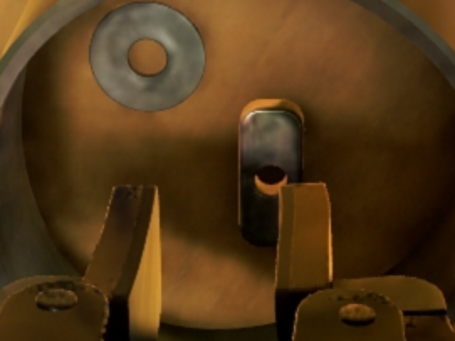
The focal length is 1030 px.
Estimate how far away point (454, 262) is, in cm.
17.1
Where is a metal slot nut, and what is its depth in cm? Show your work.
Position in the image: (269, 121)
Opposite edges: (238, 173), (301, 173)
Apparent size = 301 - 238 = 63 px
True size ~ 1.1 cm
Distance from the camera = focal length * true size / apparent size = 1030 * 1.1 / 63 = 18.0 cm
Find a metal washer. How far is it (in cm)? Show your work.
Position in the image: (145, 14)
Opposite edges: (106, 15), (188, 97)
Apparent size = sqrt((188 - 106)**2 + (97 - 15)**2) = 116 px
True size ~ 1.9 cm
Distance from the camera = focal length * true size / apparent size = 1030 * 1.9 / 116 = 16.9 cm
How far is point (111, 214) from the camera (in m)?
0.146
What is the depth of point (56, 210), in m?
0.186
